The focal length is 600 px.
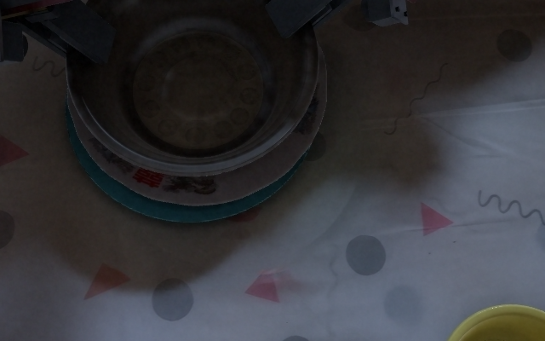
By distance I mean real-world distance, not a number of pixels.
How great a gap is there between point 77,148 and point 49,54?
97 mm

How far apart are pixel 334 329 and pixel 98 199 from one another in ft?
0.692

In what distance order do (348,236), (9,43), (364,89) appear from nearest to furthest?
(9,43) → (348,236) → (364,89)

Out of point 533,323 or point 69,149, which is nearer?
point 533,323

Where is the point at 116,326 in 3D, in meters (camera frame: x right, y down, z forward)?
(-0.117, 0.117, 0.452)

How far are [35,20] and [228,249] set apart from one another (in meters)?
0.215

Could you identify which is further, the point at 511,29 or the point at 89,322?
the point at 511,29

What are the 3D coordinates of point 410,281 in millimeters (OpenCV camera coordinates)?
(108, 87, 470)

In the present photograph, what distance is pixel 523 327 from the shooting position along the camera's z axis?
44.4cm

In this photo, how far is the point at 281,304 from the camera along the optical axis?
0.461 metres

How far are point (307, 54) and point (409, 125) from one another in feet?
0.415

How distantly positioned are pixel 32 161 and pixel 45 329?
134 millimetres

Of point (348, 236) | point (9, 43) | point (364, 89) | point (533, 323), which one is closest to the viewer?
point (9, 43)

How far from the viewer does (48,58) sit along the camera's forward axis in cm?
51.7

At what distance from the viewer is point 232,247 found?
474 millimetres

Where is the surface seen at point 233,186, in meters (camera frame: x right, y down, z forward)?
(-0.029, 0.012, 0.452)

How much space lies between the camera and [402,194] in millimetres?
491

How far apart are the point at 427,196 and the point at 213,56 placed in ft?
0.683

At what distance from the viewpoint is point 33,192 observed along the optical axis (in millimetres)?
481

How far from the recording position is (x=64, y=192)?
482mm

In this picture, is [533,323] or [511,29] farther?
[511,29]

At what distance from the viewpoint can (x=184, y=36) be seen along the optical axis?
0.492m

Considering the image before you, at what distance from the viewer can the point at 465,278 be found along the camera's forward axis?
47.2cm
